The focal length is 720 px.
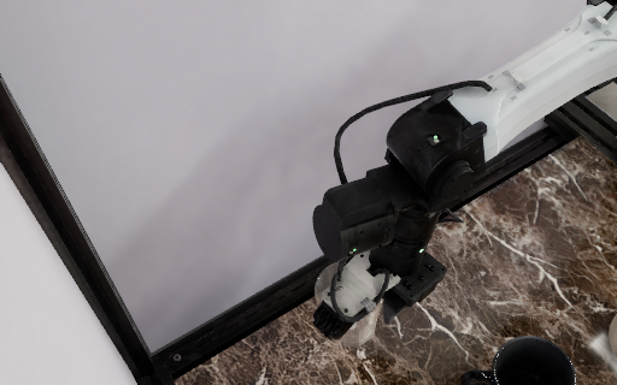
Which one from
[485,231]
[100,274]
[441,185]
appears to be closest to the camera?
[441,185]

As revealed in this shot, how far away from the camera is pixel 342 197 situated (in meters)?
0.655

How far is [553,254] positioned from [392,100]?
1.396 feet

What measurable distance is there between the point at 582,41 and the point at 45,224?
0.527 m

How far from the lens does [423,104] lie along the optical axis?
0.662 metres

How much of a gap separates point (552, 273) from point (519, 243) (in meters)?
0.060

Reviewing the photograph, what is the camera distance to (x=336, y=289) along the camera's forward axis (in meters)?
0.742

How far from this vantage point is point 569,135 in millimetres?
1130

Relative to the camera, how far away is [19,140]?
0.601 meters

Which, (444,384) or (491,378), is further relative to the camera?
(444,384)

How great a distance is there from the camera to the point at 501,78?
656 mm

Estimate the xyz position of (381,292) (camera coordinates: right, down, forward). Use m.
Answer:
(0.074, 0.102, 0.728)

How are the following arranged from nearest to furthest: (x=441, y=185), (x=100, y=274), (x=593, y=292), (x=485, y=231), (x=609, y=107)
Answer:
(x=441, y=185) → (x=100, y=274) → (x=593, y=292) → (x=485, y=231) → (x=609, y=107)

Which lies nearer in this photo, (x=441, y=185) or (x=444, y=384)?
(x=441, y=185)

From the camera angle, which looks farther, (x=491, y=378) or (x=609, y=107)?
(x=609, y=107)

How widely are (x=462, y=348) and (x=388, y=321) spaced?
0.138 m

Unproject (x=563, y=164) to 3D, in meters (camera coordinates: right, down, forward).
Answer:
(0.381, -0.042, 1.073)

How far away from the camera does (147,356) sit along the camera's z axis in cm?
93.1

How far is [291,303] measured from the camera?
1.004 metres

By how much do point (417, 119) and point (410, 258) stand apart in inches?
6.16

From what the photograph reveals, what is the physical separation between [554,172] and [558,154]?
0.037 m

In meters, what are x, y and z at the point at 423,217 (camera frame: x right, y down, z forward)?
(0.110, 0.024, 0.689)

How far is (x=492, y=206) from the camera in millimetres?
1035
